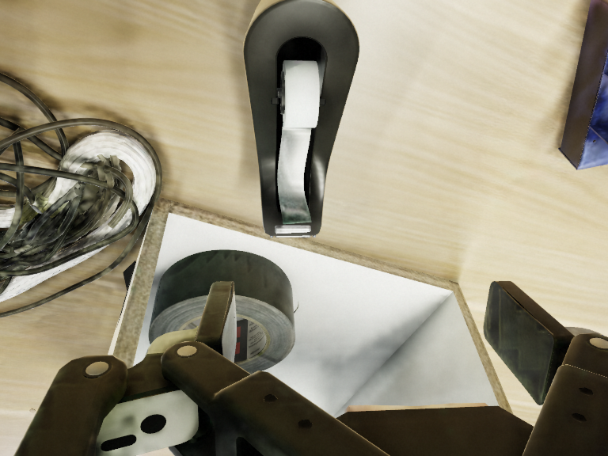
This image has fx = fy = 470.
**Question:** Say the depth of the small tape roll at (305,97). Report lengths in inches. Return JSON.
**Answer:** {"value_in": 10.6}

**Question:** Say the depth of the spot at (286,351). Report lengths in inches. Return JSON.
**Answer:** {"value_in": 17.0}

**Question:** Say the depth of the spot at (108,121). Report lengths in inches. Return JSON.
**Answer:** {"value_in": 12.7}

